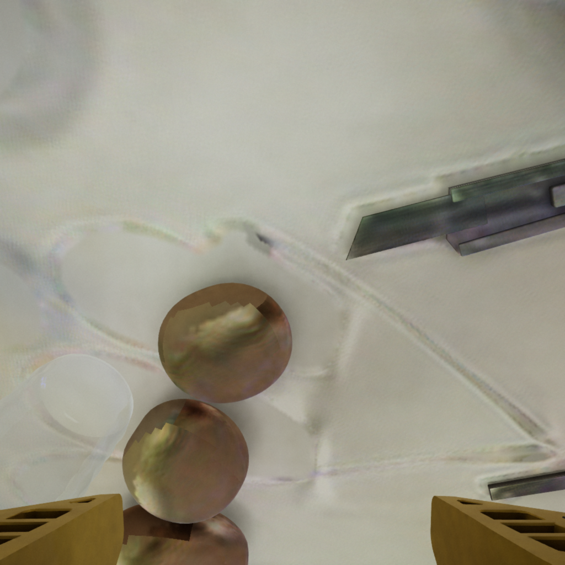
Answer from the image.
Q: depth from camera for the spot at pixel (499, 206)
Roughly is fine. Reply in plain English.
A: The depth at the spot at pixel (499, 206) is 19 centimetres.
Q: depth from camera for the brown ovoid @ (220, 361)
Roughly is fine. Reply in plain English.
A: The depth at the brown ovoid @ (220, 361) is 19 centimetres.
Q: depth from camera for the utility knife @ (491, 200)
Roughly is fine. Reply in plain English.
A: The depth at the utility knife @ (491, 200) is 19 centimetres.
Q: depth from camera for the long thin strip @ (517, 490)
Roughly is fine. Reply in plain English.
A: The depth at the long thin strip @ (517, 490) is 24 centimetres.
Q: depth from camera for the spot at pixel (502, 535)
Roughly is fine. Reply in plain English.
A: The depth at the spot at pixel (502, 535) is 8 centimetres.
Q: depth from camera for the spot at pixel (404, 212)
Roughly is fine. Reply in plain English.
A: The depth at the spot at pixel (404, 212) is 20 centimetres.
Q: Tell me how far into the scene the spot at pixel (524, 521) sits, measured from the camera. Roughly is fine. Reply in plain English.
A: The spot at pixel (524, 521) has a depth from the camera of 10 centimetres.
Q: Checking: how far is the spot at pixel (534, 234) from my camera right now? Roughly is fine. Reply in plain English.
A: From the lens, the spot at pixel (534, 234) is about 19 centimetres away.
